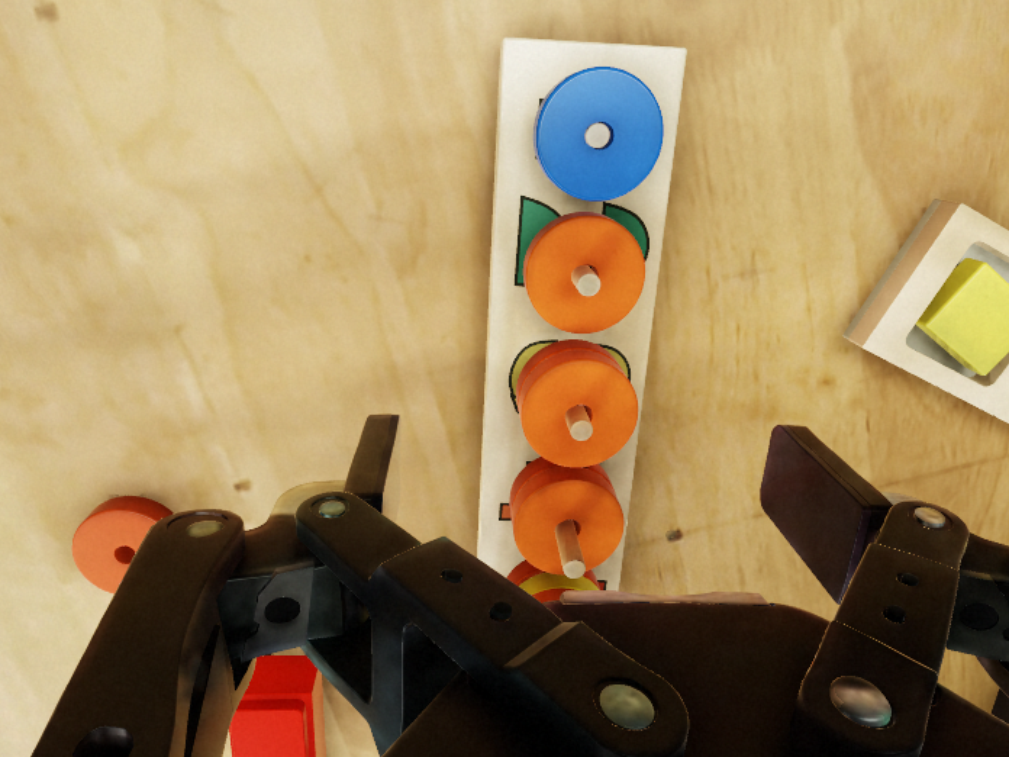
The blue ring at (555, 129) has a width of thirty-seven millimetres.
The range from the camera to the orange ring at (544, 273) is two hundred eight millimetres.
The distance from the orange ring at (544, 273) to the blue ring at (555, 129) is forty-one millimetres.
